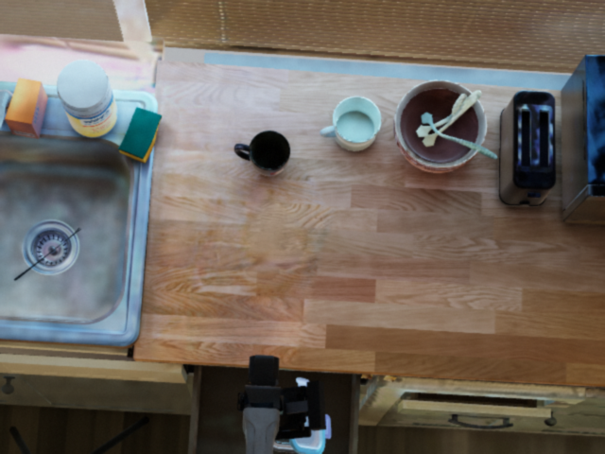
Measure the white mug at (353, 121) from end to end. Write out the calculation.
Real size ≈ 11.7 cm
Edges: (341, 146), (365, 98)
Size in pixels = √((365 − 341)² + (146 − 98)²) = 54 px
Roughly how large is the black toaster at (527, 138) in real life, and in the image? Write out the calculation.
Real size ≈ 24.4 cm
Edges: (527, 90), (527, 207)
Size in pixels = 207 − 90 = 117 px
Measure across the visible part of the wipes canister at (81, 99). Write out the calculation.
Real size ≈ 10.5 cm
Edges: (63, 106), (112, 90)
Size in pixels = √((112 − 63)² + (106 − 90)²) = 52 px
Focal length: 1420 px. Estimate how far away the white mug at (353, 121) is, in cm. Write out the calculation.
Distance = focal length × real size / size in pixels = 1420 × 11.7 / 54 = 307.7 cm
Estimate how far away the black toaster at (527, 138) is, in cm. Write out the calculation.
Distance = focal length × real size / size in pixels = 1420 × 24.4 / 117 = 296.1 cm
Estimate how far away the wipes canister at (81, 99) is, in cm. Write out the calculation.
Distance = focal length × real size / size in pixels = 1420 × 10.5 / 52 = 286.7 cm
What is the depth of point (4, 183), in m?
3.156
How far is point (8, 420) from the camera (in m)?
3.767
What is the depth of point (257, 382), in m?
2.628
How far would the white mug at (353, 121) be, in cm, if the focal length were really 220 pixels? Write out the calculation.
Distance = focal length × real size / size in pixels = 220 × 11.7 / 54 = 47.7 cm
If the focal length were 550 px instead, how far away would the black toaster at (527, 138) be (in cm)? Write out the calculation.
Distance = focal length × real size / size in pixels = 550 × 24.4 / 117 = 114.7 cm
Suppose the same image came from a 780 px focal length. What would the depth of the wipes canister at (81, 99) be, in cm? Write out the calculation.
Distance = focal length × real size / size in pixels = 780 × 10.5 / 52 = 157.5 cm
